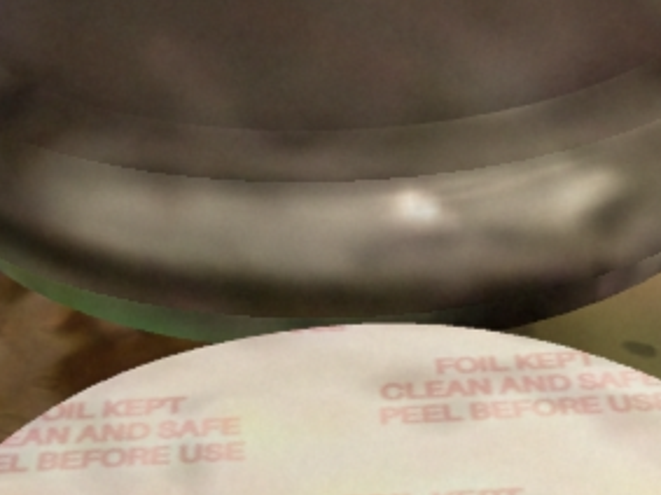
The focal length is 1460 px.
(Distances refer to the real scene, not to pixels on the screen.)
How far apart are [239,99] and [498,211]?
31 mm

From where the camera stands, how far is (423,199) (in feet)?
0.513

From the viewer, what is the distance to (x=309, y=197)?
15.6 cm

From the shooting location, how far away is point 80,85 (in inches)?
6.67

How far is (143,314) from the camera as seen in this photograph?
173 mm

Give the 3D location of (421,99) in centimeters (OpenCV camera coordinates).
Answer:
(1.0, -1.6, 16.1)

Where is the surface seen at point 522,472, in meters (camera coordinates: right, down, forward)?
(0.012, 0.015, 0.095)

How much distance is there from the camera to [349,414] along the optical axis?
10.0cm

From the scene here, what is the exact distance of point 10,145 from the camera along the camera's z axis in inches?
6.61

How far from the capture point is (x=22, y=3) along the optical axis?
0.170 metres

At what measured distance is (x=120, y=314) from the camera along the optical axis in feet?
0.573

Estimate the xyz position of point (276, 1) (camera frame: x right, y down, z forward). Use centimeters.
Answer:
(-0.6, -2.6, 15.5)

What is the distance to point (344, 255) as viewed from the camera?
15.7 centimetres
